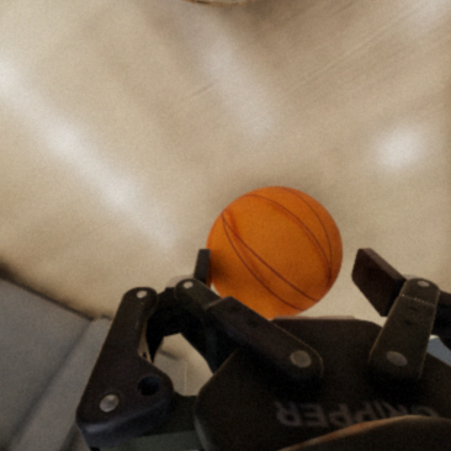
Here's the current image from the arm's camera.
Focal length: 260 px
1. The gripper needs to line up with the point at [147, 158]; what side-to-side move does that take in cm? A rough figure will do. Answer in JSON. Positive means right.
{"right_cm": -9}
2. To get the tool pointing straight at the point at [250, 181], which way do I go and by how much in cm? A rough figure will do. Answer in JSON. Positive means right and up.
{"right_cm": -2, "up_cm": 3}
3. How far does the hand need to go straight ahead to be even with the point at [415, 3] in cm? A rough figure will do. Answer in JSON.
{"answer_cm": 5}
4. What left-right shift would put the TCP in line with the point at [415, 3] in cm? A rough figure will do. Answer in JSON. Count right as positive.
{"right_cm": 7}
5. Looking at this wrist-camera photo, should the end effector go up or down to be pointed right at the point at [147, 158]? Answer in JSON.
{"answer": "up"}
